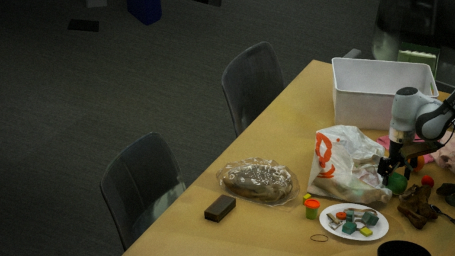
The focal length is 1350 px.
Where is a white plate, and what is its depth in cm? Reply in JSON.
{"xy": [377, 229], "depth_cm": 439.3}
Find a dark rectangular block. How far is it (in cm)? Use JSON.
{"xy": [219, 214], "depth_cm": 435.7}
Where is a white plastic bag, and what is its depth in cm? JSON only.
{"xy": [343, 158], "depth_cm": 458.1}
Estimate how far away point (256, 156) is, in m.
4.771
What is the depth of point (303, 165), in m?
4.739
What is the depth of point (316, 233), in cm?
435.2
